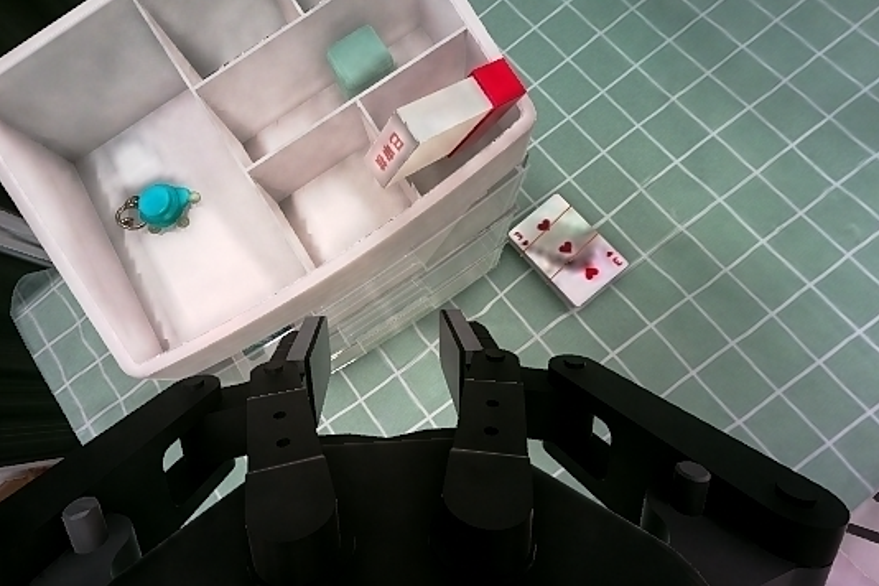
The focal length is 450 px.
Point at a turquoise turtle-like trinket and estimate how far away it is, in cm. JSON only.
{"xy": [165, 198], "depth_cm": 22.6}
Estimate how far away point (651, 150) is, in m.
0.395
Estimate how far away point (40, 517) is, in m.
0.071
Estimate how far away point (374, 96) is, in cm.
20.0
